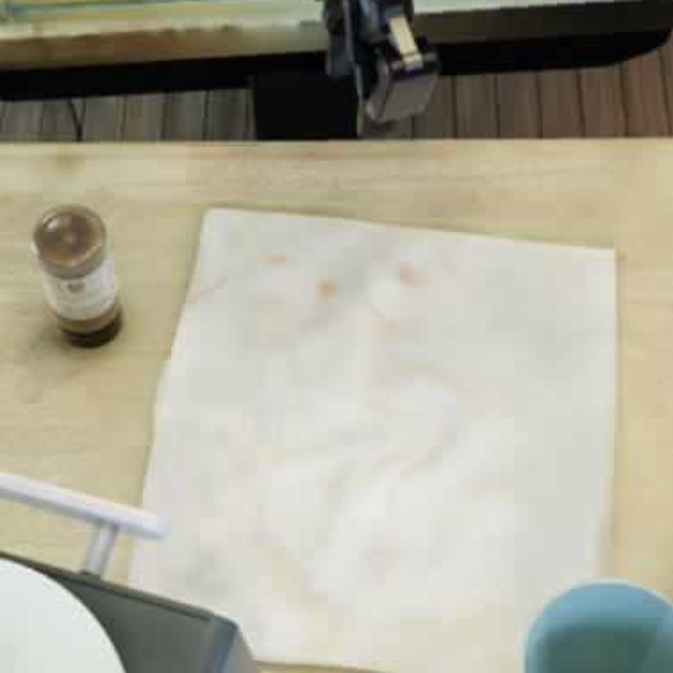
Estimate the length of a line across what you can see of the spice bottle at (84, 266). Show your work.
Actual size ≈ 4.3 cm
Opposite edges: (42, 277), (112, 260)
Apparent size = √((112 - 42)² + (277 - 260)²) = 72 px
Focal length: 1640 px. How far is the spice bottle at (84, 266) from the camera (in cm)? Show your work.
Depth = focal length × actual size / apparent size = 1640 × 4.3 / 72 = 97.9 cm
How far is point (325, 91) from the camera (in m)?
1.343
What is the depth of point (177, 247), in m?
1.085
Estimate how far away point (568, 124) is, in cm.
223.1
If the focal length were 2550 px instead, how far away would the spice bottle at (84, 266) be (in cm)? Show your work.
Depth = focal length × actual size / apparent size = 2550 × 4.3 / 72 = 152.3 cm
